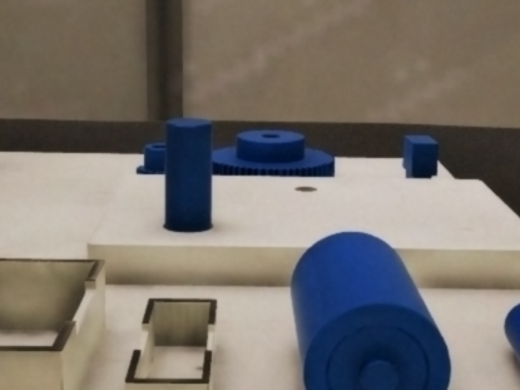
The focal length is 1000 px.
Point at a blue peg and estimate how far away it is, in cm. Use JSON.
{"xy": [181, 203], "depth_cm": 33.7}
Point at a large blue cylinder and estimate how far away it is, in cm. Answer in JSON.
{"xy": [347, 302], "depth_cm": 22.0}
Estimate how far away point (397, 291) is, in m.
0.227
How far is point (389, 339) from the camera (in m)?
0.219
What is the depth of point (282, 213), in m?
0.365
